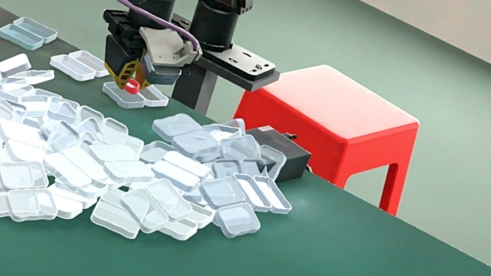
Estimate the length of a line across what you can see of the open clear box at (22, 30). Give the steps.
True size ≈ 6.0 cm
Endpoints: (8, 24), (47, 42)
Size in the image = sqrt((47 - 8)^2 + (42 - 24)^2) = 43 px
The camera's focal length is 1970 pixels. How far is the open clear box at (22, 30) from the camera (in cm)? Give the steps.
Depth = focal length * true size / size in the image = 1970 * 6.0 / 43 = 274.9 cm
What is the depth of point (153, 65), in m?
2.502
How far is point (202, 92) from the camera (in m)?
2.822
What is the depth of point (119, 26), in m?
2.542
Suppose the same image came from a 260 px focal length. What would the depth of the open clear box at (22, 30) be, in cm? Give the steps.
Depth = focal length * true size / size in the image = 260 * 6.0 / 43 = 36.3 cm
